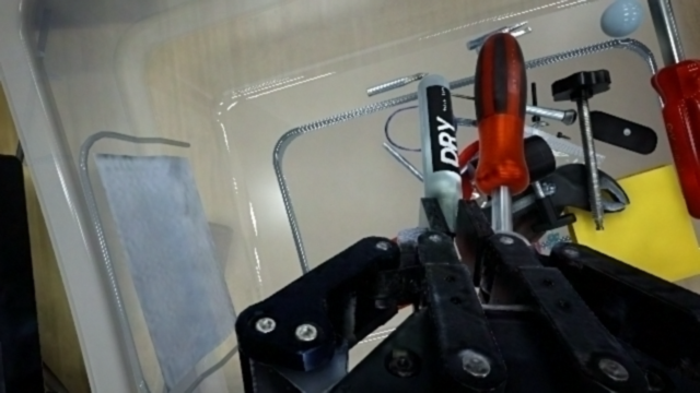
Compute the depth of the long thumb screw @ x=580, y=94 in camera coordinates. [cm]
roughly 24 cm
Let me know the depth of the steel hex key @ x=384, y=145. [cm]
roughly 27 cm
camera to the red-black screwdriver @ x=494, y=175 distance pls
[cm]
roughly 21 cm
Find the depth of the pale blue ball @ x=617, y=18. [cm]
roughly 24 cm
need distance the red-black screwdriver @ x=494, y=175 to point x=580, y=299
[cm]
roughly 12 cm
